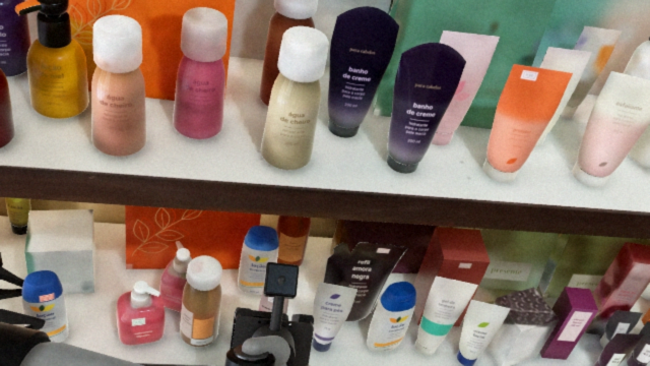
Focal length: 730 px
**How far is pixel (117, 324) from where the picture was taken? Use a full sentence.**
Seen from the camera, pixel (117, 324) lies at a depth of 112.5cm.

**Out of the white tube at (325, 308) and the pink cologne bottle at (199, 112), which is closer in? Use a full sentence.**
Looking at the white tube at (325, 308) and the pink cologne bottle at (199, 112), the camera sits closer to the pink cologne bottle.

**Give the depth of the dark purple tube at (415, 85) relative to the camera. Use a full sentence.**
The scene depth at the dark purple tube at (415, 85) is 88.3cm.

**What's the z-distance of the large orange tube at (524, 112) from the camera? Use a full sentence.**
The z-distance from the camera to the large orange tube at (524, 112) is 91.6cm.

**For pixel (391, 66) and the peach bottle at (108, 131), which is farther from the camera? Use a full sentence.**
Measured from the camera, the farther of pixel (391, 66) and the peach bottle at (108, 131) is pixel (391, 66).

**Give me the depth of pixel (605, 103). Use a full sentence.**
Pixel (605, 103) has a depth from the camera of 93.9cm.

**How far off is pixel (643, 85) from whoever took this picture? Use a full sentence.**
From where the picture was taken, pixel (643, 85) is about 92.1cm away.

